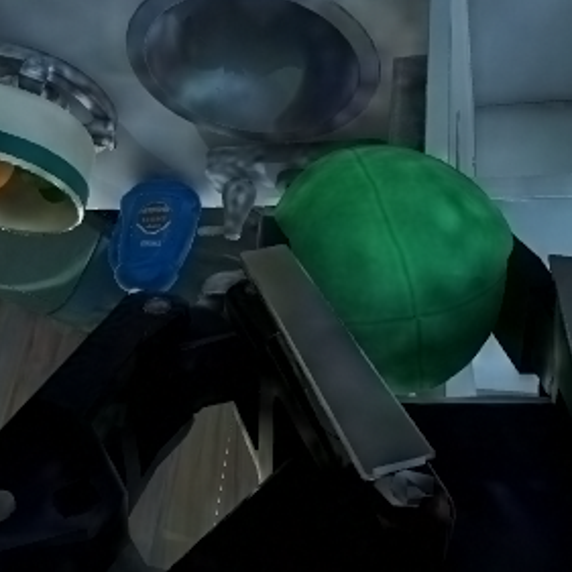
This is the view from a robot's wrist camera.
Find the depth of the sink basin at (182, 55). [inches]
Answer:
Estimated at 17.7 inches.
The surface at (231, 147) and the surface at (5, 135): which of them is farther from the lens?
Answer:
The more distant is the surface at (231, 147).
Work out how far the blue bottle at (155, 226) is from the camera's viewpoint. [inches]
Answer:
Somewhere near 21.7 inches.
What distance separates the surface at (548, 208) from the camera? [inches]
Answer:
Somewhere near 8.9 inches.
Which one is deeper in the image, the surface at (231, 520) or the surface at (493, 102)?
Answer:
The surface at (493, 102) is further away.
